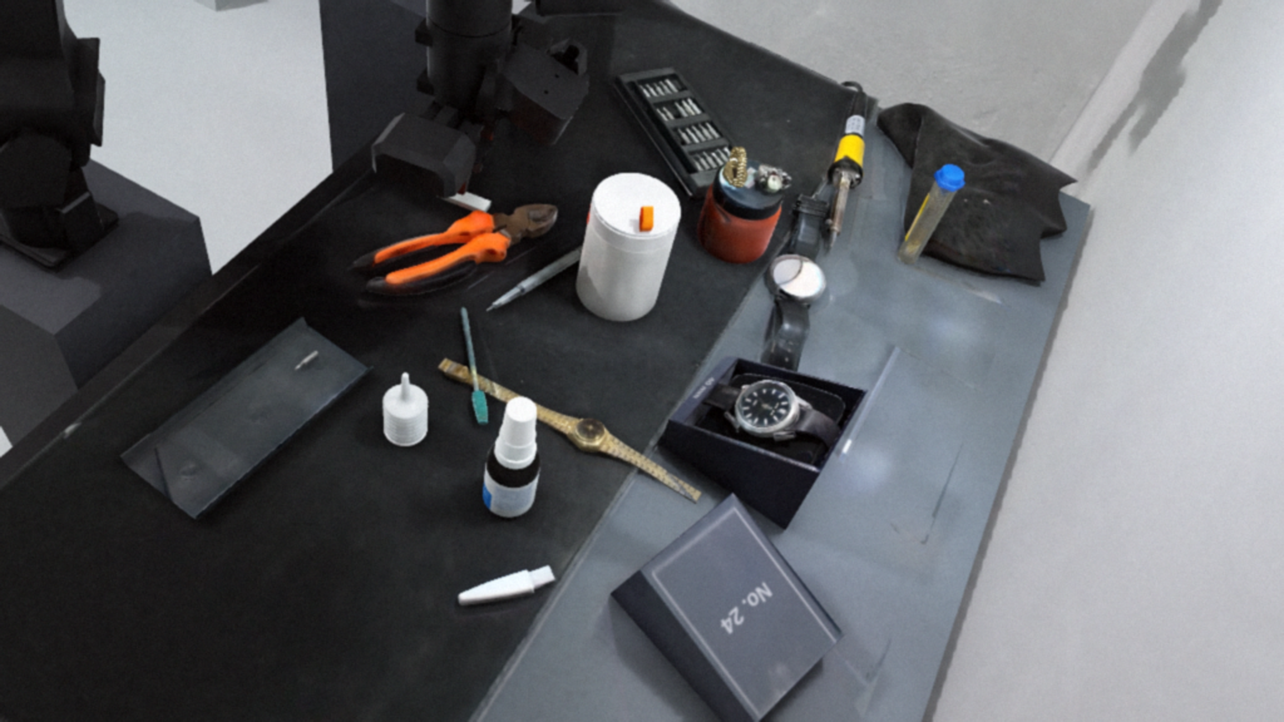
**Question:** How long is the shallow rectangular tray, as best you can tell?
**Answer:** 15.2 centimetres

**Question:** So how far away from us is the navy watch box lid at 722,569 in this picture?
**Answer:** 62.3 centimetres

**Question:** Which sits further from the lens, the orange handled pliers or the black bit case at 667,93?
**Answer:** the black bit case

